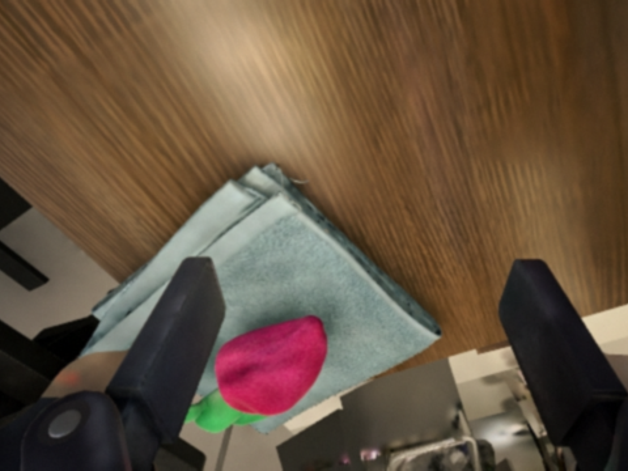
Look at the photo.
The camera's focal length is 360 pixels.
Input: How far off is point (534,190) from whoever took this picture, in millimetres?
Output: Estimated at 191 mm.
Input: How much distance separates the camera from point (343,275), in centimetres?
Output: Roughly 21.0 cm from the viewpoint.
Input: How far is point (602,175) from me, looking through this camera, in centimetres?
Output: About 18.3 cm from the camera.
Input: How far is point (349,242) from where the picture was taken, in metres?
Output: 0.216 m from the camera.
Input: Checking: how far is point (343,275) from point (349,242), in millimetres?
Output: Roughly 20 mm in a straight line.
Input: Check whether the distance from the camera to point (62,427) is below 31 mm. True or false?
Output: false
